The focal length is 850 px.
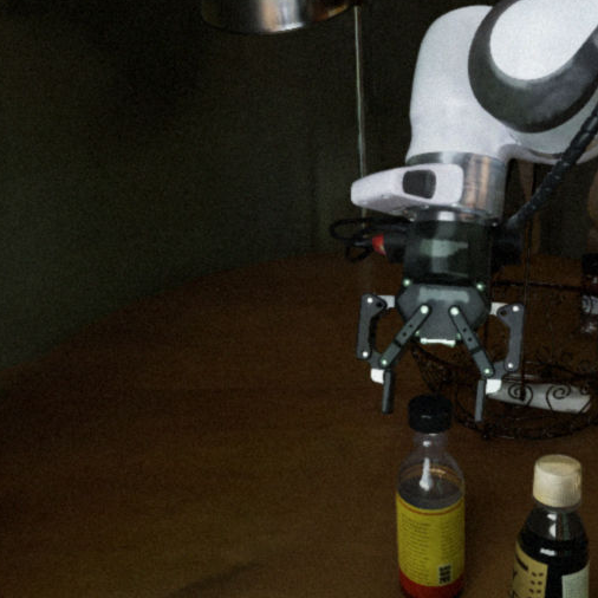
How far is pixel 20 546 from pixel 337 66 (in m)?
1.171

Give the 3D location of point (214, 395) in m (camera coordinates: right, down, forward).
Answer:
(-0.118, 0.135, 1.185)

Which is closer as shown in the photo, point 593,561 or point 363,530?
point 593,561

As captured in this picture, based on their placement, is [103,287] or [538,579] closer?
[538,579]

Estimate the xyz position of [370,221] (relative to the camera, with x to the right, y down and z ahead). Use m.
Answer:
(0.077, -0.083, 0.919)

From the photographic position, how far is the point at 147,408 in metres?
1.163

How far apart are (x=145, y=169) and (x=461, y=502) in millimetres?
985

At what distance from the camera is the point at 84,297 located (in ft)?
5.006

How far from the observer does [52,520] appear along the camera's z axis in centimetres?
93.9

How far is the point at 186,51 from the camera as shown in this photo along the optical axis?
4.999ft

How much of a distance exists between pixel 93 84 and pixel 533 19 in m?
0.988

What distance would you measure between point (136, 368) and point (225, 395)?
173mm

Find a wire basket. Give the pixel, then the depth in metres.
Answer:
(540,381), 0.928 metres

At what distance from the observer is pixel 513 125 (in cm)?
63.4

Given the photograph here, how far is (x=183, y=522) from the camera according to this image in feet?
3.017

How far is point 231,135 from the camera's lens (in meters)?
1.626

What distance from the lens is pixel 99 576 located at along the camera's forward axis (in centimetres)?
84.7

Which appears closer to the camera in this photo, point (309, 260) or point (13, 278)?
point (13, 278)
